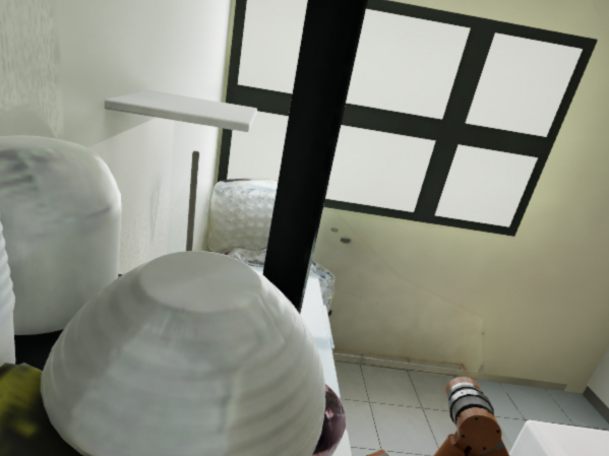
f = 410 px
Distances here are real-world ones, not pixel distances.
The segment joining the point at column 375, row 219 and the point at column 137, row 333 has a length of 87.9 inches.
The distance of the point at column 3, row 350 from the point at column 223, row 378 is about 4.5 inches.
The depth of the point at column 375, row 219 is 91.9 inches.
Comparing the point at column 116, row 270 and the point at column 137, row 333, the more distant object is the point at column 116, row 270.
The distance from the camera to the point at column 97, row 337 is 6.2 inches.
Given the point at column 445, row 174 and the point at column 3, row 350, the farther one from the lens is the point at column 445, row 174.
